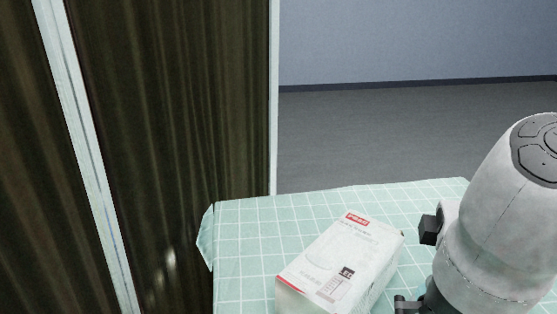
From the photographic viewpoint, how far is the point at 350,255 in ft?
1.686

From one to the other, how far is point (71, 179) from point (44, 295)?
0.589ft

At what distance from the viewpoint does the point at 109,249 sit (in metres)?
0.675

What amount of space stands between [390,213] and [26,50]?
2.278 feet

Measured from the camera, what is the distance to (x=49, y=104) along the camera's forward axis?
508 mm

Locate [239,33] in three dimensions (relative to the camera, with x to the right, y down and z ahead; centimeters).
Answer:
(-8.7, -27.8, 77.8)

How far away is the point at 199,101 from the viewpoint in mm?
750

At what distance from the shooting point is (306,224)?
705mm

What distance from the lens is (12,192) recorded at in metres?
0.459

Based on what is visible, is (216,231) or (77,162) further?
(216,231)

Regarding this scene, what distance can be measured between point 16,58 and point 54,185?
188 mm

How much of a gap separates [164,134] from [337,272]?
0.440m

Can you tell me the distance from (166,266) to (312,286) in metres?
0.494

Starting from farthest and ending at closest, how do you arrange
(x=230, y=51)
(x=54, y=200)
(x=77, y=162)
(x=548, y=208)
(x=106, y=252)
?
1. (x=230, y=51)
2. (x=106, y=252)
3. (x=77, y=162)
4. (x=54, y=200)
5. (x=548, y=208)

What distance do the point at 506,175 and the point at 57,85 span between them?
0.582 meters

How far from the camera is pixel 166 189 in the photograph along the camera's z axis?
2.482ft

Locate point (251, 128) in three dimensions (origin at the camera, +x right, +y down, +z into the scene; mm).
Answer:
(-70, -75, 913)

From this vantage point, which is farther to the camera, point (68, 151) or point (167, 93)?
point (167, 93)

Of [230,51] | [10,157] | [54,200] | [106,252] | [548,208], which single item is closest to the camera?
[548,208]

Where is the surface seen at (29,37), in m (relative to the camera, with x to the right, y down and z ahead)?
(-0.336, -0.160, 0.465)

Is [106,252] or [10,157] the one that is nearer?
[10,157]

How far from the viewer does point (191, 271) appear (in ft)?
2.975

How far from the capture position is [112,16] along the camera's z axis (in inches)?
22.03
